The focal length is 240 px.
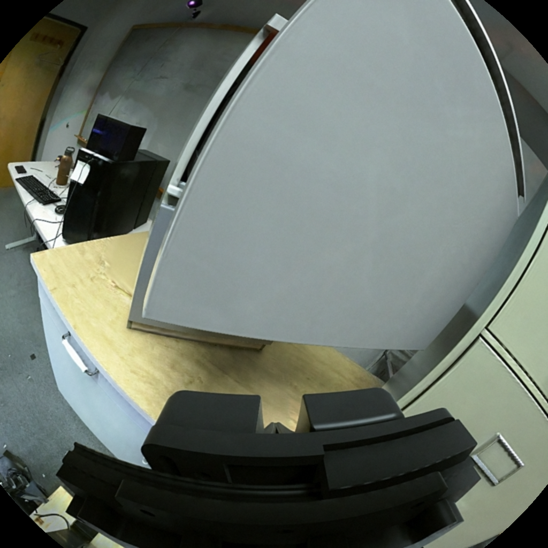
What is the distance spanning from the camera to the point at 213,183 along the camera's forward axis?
85 millimetres

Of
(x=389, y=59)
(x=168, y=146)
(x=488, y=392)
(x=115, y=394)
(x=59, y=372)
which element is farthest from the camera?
(x=168, y=146)

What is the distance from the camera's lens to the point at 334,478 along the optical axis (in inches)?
0.99

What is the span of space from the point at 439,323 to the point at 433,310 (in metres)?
0.062

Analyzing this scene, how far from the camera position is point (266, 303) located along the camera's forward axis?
0.130 metres

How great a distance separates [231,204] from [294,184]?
0.027 meters

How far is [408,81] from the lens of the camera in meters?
0.078

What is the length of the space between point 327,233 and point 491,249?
27.3 cm

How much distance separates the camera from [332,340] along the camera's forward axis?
179mm

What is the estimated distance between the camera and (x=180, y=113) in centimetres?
114.8

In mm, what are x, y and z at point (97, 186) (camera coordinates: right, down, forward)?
(-643, -319, 660)

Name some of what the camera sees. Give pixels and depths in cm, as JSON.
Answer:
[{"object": "black box", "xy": [121, 146], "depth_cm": 64.0}, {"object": "grey cabinet", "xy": [344, 166], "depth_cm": 9.8}, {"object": "keyboard", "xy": [38, 187], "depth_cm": 84.4}]

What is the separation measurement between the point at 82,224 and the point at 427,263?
3.470 feet

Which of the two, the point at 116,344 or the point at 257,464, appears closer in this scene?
the point at 257,464

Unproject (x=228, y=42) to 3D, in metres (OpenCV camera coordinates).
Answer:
(-0.275, -1.412, 0.938)

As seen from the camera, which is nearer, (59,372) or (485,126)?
(485,126)

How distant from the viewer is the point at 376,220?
0.403 feet

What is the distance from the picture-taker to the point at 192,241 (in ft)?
0.314
